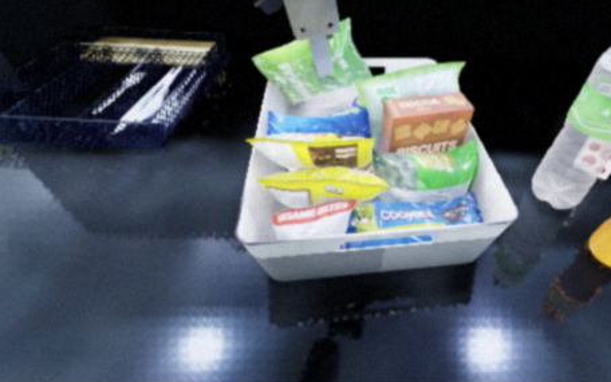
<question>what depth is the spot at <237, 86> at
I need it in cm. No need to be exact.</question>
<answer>64 cm.</answer>
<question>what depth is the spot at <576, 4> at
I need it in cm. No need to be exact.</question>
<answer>54 cm.</answer>
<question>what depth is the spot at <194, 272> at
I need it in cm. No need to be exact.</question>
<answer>38 cm.</answer>
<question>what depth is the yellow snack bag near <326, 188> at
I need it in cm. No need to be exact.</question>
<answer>32 cm.</answer>
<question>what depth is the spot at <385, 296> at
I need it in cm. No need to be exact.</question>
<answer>33 cm.</answer>
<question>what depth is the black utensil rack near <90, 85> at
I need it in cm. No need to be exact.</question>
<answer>65 cm.</answer>
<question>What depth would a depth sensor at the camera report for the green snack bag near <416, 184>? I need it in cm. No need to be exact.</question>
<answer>32 cm.</answer>
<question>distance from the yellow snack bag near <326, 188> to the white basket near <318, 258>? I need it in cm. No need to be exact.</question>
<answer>6 cm.</answer>
